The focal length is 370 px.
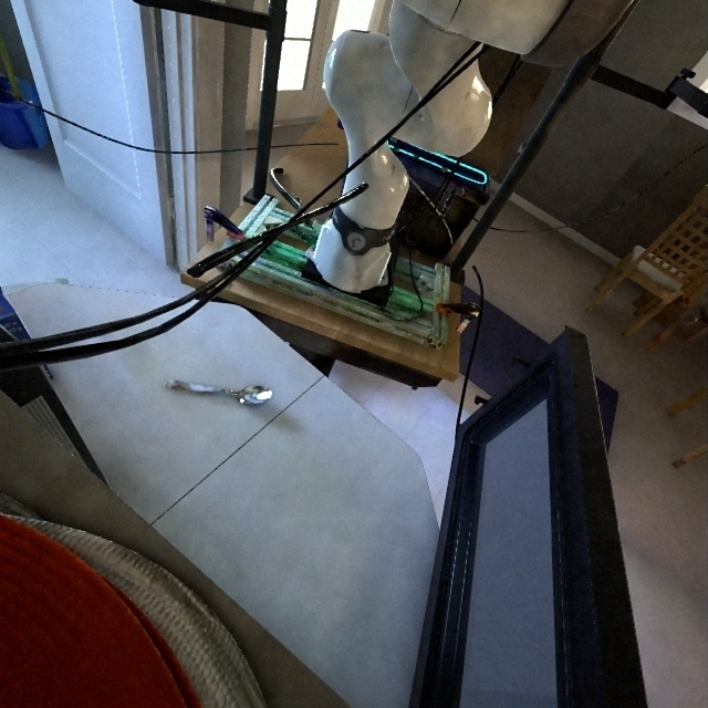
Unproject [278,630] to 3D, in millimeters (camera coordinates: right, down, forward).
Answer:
(-90, 327, 435)

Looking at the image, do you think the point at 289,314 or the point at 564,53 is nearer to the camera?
the point at 564,53

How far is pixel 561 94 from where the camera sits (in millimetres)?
670

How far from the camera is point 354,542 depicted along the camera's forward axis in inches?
20.43

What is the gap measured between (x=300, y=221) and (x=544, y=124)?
62.4 centimetres

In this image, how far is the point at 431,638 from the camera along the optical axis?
430mm

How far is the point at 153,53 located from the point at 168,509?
134.3 cm

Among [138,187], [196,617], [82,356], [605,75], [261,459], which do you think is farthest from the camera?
[138,187]

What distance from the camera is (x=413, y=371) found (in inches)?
31.85

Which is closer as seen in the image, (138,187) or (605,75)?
(605,75)

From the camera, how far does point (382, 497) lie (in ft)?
1.88

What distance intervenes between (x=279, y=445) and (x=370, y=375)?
111.3 centimetres

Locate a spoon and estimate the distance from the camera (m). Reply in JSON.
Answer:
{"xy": [258, 394], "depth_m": 0.606}

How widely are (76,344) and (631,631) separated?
0.74m

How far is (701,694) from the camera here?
1243 mm

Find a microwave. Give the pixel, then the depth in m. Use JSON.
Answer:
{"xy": [540, 500], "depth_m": 0.393}

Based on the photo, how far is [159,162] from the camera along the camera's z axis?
1.35 m

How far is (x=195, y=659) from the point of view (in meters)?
0.17

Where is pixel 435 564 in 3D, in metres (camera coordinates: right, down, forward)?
(0.112, 0.289, 0.503)
